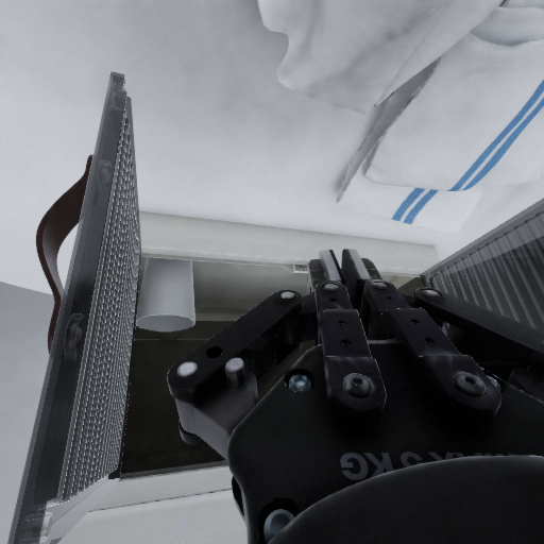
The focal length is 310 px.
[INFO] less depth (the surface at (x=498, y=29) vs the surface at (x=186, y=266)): The surface at (x=498, y=29)
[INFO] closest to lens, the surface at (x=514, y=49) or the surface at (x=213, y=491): The surface at (x=514, y=49)
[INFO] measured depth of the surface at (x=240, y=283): 52.3 centimeters
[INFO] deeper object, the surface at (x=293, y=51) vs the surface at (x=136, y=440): The surface at (x=136, y=440)
